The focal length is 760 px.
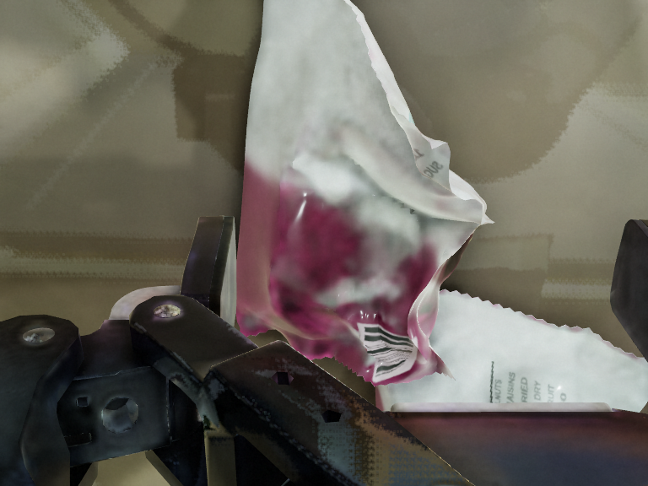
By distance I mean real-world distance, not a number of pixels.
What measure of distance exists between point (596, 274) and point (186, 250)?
4.66 inches

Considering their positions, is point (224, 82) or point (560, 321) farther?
point (560, 321)

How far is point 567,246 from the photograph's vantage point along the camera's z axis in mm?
216

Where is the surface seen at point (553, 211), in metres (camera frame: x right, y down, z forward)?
(0.064, -0.009, 0.211)

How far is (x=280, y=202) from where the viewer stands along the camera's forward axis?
17.9cm

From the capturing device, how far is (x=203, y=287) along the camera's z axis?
12.6 centimetres

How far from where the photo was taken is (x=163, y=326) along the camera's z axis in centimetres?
11.1

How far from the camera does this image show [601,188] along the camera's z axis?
0.686ft

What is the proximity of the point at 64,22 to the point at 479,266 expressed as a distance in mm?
128

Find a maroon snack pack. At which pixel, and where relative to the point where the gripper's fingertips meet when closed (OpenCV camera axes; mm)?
[354, 167], offset (-15, -15, 3)

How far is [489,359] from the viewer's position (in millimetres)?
207

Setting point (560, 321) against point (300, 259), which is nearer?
point (300, 259)

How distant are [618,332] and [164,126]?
0.479ft

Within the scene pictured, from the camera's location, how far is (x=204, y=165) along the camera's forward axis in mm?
202

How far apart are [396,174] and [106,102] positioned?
80 millimetres

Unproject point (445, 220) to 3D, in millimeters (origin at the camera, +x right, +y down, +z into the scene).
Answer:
(29, -5, 182)

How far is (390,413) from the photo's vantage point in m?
0.099

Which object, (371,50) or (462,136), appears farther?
(462,136)
